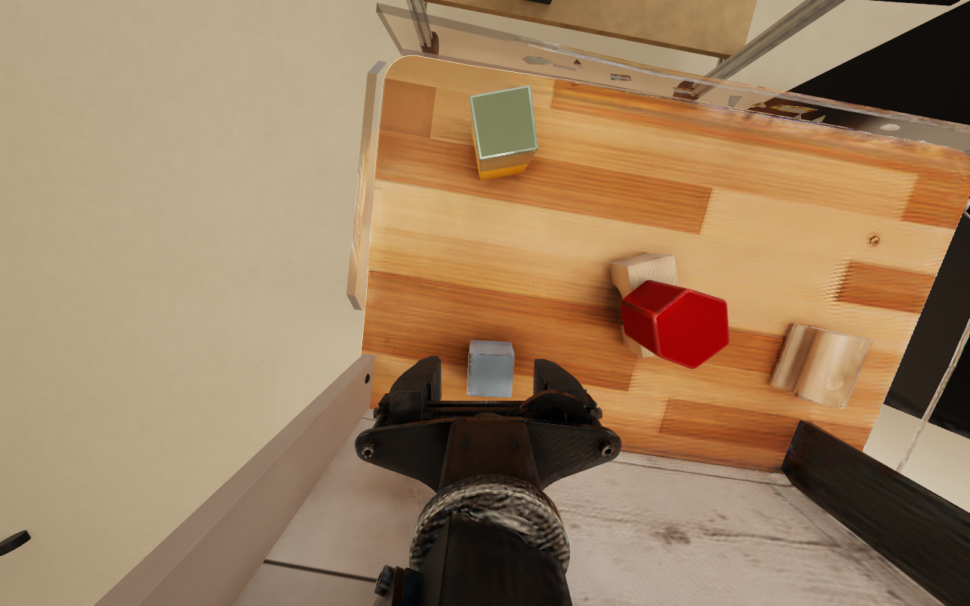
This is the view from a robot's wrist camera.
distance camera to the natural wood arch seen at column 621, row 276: 214 mm
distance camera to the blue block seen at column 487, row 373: 213 mm
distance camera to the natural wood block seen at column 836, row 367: 213 mm
